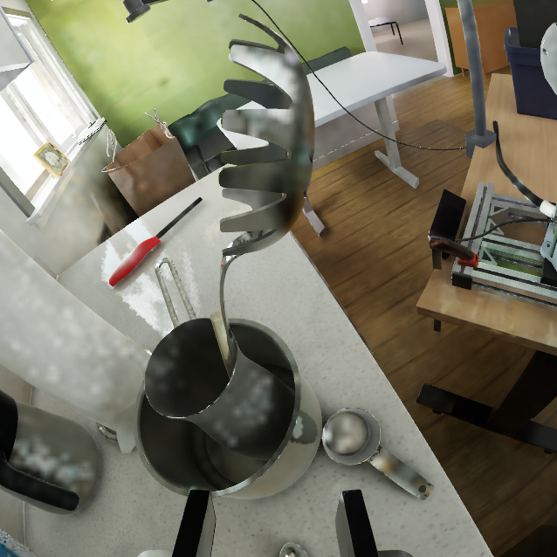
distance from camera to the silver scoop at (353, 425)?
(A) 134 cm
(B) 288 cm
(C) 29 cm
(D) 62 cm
(C) 29 cm
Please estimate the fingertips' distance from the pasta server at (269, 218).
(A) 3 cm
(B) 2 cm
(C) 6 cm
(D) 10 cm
(D) 10 cm
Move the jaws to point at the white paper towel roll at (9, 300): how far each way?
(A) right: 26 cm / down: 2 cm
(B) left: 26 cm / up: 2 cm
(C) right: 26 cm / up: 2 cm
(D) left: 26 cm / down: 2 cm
(B) left: 26 cm / up: 2 cm
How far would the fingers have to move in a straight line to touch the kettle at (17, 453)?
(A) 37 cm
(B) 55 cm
(A) 37 cm
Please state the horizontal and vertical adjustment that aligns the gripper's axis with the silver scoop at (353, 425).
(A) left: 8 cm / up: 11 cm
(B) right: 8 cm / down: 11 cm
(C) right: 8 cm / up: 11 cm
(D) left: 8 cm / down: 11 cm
(B) right: 8 cm / down: 11 cm
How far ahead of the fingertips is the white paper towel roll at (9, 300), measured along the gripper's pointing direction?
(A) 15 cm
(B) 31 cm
(A) 15 cm
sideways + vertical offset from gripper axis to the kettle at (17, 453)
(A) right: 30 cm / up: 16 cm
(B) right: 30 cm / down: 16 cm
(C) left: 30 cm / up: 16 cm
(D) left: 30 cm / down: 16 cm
(D) left: 30 cm / down: 16 cm
